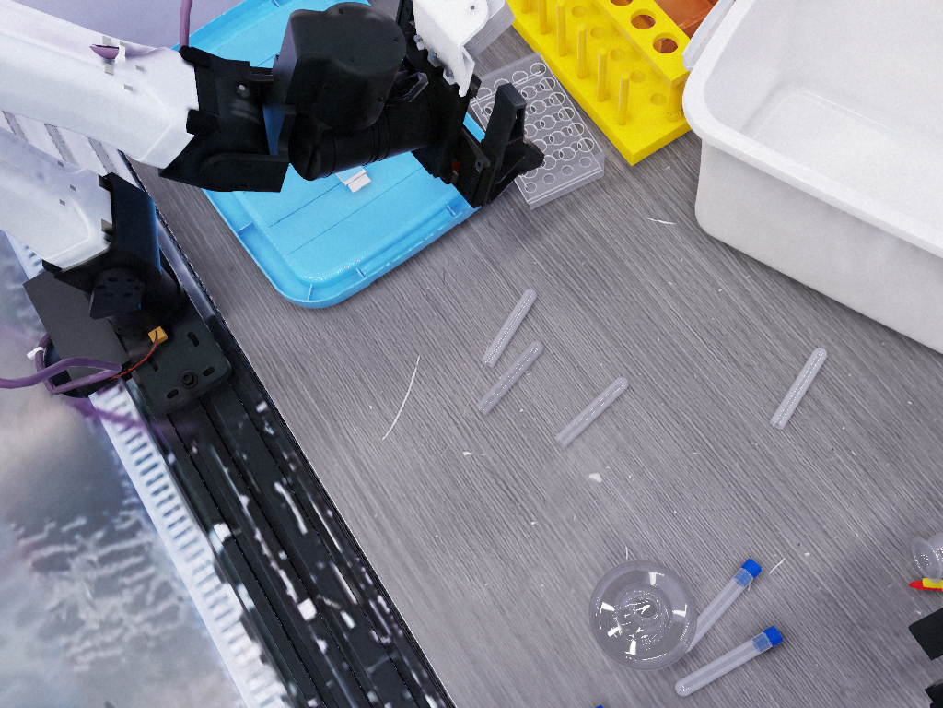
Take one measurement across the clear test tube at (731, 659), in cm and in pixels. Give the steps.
Real size ≈ 7.9 cm
Edge pixels: (676, 692), (768, 638)
Apparent size = √((768 − 676)² + (692 − 638)²) = 107 px
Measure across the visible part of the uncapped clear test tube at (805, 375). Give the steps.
Real size ≈ 7.6 cm
Edge pixels: (775, 426), (823, 348)
Apparent size = √((823 − 775)² + (426 − 348)²) = 92 px
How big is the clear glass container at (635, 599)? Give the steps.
Real size ≈ 7.6 cm
Edge pixels: (642, 560), (642, 670)
Apparent size = 670 − 560 = 110 px
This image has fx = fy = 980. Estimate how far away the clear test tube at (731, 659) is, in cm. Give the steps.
Distance from the camera = focal length × real size / apparent size = 980 × 7.9 / 107 = 72.4 cm
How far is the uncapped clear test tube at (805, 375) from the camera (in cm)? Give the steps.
Distance from the camera = focal length × real size / apparent size = 980 × 7.6 / 92 = 81.0 cm
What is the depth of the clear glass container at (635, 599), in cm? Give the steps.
Distance from the camera = focal length × real size / apparent size = 980 × 7.6 / 110 = 67.7 cm
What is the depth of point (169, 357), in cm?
83.8
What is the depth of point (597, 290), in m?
0.852
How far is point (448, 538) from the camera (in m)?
0.784
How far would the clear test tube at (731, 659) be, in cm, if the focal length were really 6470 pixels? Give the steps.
Distance from the camera = focal length × real size / apparent size = 6470 × 7.9 / 107 = 477.7 cm
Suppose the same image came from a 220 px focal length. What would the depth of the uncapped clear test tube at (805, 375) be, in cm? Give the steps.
Distance from the camera = focal length × real size / apparent size = 220 × 7.6 / 92 = 18.2 cm
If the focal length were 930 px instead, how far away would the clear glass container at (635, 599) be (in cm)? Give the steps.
Distance from the camera = focal length × real size / apparent size = 930 × 7.6 / 110 = 64.3 cm
